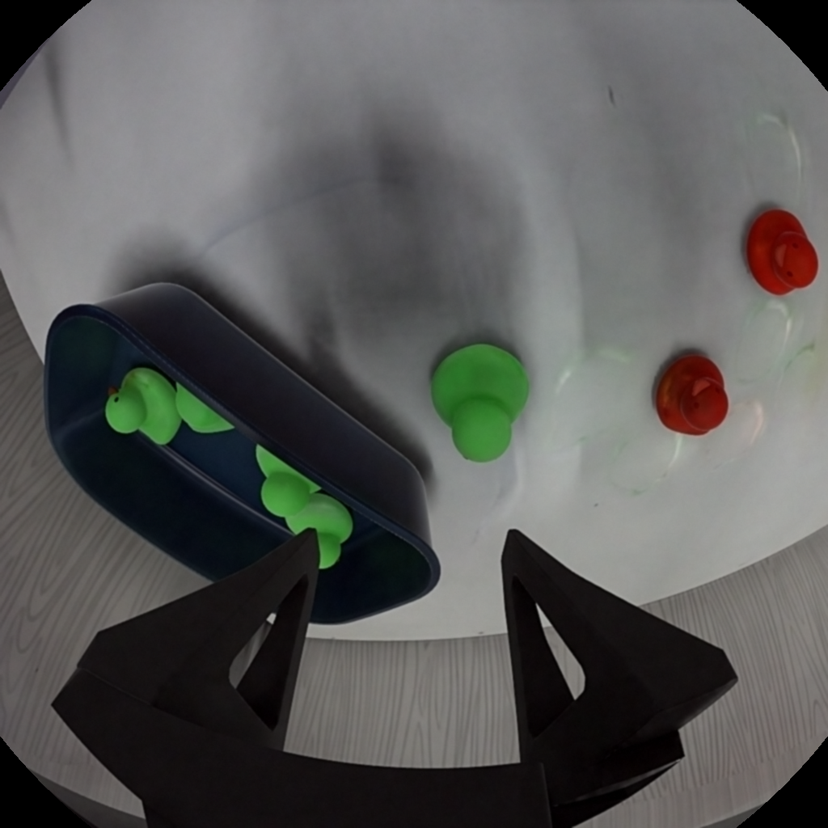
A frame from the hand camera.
Depth-wise, along the approach, the red rubber duck at <768, 252> lies in front of the fingers by 4.8 centimetres.
To be level with the green rubber duck at <475, 399>, the gripper must still advance 6.9 centimetres.
The Euclidean distance from the gripper fingertips to the spot at <420, 162> is 14.6 centimetres.
The gripper-frame move from the fingertips to the spot at <724, 169> is 15.2 centimetres to the right, 15.2 centimetres up and 5.9 centimetres forward.
Moving straight along its axis, the tool tip reaches the level of the spot at <376, 44> after 5.8 centimetres.
Aiming the end effector at the red rubber duck at <768, 252> requires, in the camera image, a move up.
